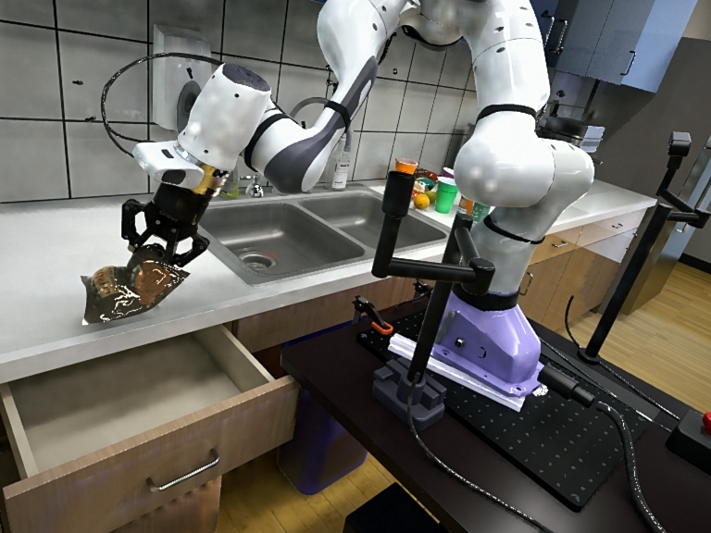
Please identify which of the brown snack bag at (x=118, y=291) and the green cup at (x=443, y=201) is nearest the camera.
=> brown snack bag
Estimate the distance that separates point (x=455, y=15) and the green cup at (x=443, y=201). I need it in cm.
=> 99
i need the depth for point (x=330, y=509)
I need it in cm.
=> 151
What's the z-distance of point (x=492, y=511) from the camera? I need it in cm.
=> 61
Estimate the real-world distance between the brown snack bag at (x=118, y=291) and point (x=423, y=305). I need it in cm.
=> 65
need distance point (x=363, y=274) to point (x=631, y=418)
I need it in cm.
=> 63
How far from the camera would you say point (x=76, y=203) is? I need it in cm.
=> 120
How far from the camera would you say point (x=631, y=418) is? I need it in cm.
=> 81
